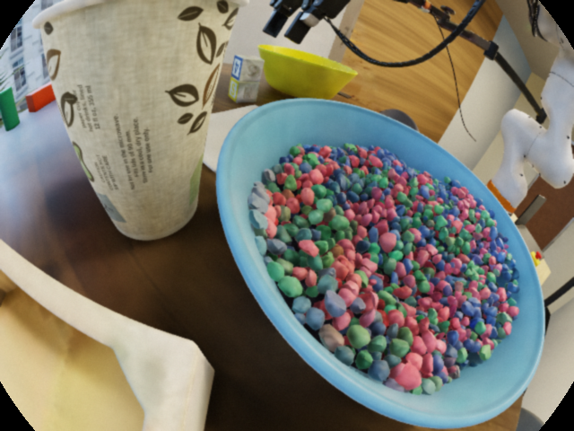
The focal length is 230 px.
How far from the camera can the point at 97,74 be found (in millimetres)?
39

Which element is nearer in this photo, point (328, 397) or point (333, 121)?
point (328, 397)

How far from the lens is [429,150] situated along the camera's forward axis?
0.473 feet

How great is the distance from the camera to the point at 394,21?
1.267m

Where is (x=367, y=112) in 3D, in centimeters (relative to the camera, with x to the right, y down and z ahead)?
(5.6, -7.2, 14.2)

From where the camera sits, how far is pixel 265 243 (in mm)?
73

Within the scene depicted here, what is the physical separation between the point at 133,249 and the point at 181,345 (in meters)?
0.097

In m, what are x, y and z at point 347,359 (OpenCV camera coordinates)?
(0.016, 0.038, 0.051)

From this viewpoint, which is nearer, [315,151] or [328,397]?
[328,397]

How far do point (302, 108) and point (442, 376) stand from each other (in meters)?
0.139

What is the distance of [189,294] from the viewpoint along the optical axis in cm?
9.8

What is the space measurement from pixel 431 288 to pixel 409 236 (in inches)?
1.15

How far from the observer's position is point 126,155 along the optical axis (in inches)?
2.57

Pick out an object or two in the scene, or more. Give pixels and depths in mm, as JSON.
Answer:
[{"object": "blue bowl", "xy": [469, 396], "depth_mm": 36}, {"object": "yellow bowl", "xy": [310, 77], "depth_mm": 284}, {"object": "white patterned paper cup", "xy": [147, 171], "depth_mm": 76}]

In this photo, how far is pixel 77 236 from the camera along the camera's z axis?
0.095m

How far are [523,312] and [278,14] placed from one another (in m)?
0.373

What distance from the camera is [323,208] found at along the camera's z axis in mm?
91

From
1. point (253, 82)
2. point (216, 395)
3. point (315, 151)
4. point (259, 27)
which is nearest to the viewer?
point (216, 395)
